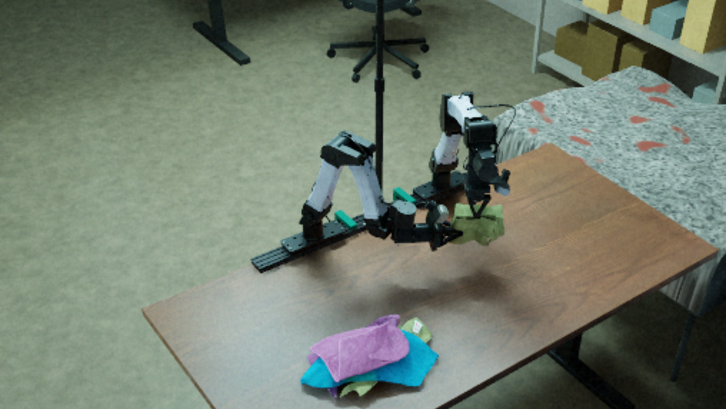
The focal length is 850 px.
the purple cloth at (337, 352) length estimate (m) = 0.23
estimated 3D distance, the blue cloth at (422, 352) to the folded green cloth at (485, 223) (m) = 0.45
